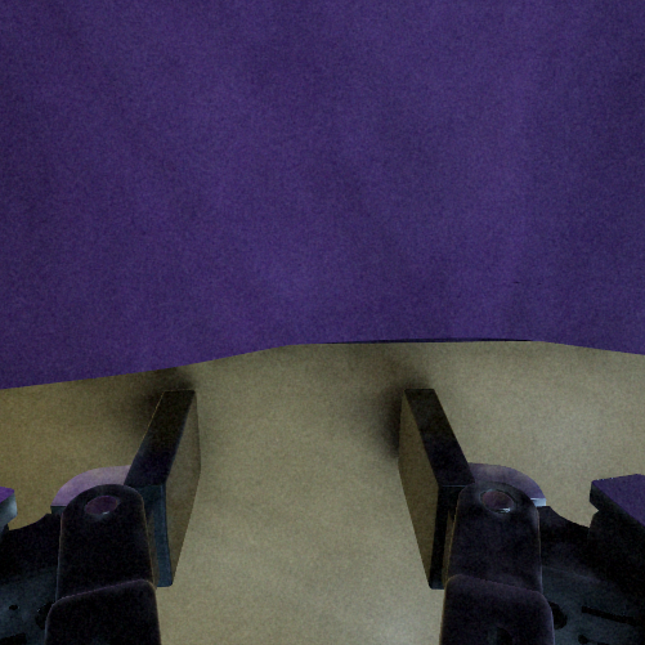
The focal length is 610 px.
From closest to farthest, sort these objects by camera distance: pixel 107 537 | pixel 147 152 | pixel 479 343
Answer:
pixel 107 537 → pixel 147 152 → pixel 479 343

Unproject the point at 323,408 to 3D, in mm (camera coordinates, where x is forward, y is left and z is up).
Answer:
(138, 0, -20)

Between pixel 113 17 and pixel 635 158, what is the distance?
9.2cm

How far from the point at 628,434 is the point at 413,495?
57mm

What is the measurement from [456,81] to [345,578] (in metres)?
0.12

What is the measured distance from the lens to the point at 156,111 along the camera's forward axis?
10.4cm

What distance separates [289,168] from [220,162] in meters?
0.01

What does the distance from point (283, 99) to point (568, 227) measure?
0.06 meters

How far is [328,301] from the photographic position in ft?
0.39

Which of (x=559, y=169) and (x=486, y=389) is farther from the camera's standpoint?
(x=486, y=389)

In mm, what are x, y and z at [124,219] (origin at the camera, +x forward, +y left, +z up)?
(103, 34, 18)

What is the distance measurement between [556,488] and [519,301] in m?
0.05

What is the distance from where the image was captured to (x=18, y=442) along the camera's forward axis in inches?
5.43

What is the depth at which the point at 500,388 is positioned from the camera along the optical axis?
13.7cm

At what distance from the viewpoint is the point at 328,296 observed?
4.70 inches

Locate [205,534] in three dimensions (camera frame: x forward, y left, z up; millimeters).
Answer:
(150, 29, -53)

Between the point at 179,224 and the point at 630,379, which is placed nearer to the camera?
the point at 179,224

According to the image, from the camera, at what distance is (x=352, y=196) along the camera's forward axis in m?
0.11

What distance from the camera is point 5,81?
9.4 centimetres

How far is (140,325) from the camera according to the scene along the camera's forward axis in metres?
0.10

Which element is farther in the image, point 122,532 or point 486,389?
point 486,389

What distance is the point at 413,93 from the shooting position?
10.7 centimetres

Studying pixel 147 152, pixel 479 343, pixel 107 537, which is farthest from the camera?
pixel 479 343
